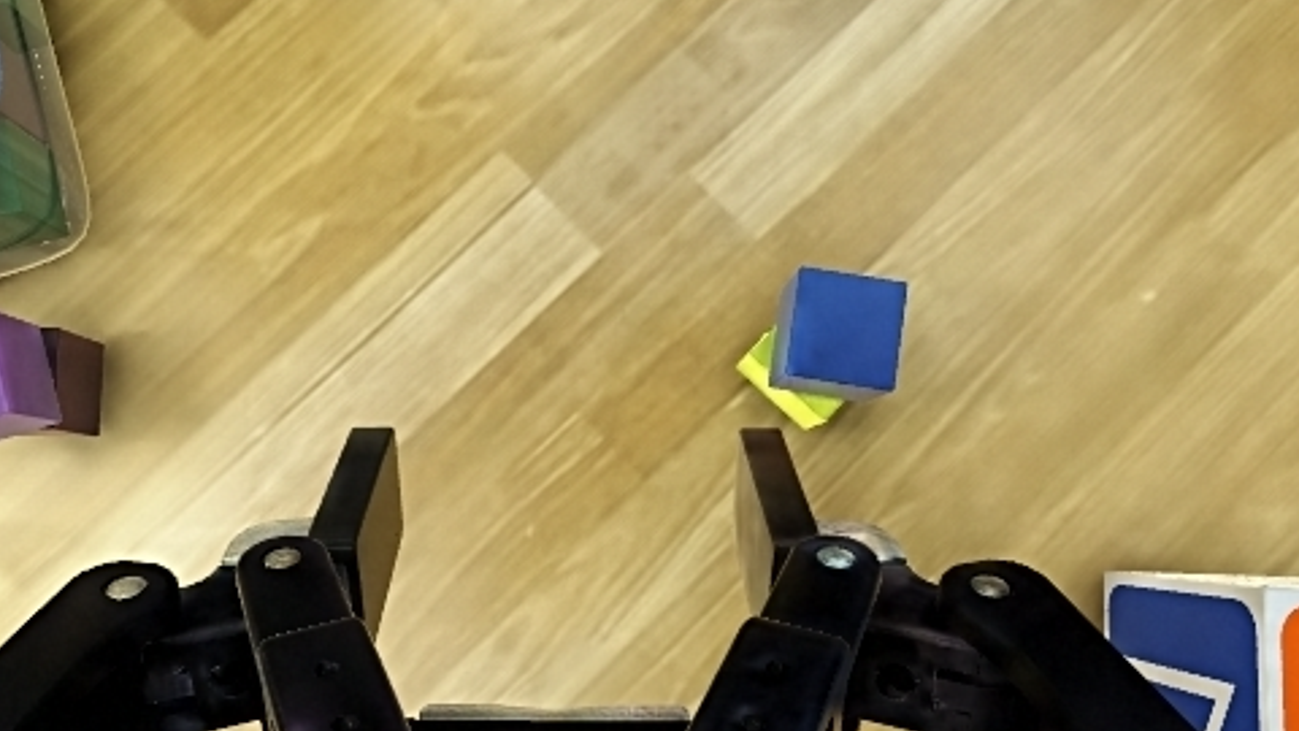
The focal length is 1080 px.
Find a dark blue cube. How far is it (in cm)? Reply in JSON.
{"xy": [851, 350], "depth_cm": 24.2}
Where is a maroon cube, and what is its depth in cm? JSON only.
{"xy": [82, 377], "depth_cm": 28.1}
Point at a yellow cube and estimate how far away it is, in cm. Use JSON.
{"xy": [756, 361], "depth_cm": 26.8}
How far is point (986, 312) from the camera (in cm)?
29.5
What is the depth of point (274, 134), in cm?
30.1
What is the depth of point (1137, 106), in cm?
30.1
